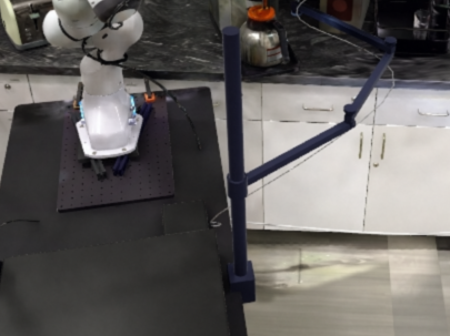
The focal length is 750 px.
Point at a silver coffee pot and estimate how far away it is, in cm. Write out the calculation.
Location: (271, 48)
Edge pixels: (260, 21), (266, 67)
Apparent size = sqrt((266 - 260)^2 + (67 - 21)^2) = 46 px
True size: about 16.1 cm
Distance = focal length * true size / apparent size = 750 * 16.1 / 46 = 262.5 cm
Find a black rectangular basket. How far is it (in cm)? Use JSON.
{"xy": [401, 26], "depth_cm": 282.8}
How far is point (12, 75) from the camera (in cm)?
257.6
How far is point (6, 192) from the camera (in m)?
2.031
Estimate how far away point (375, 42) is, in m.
2.030
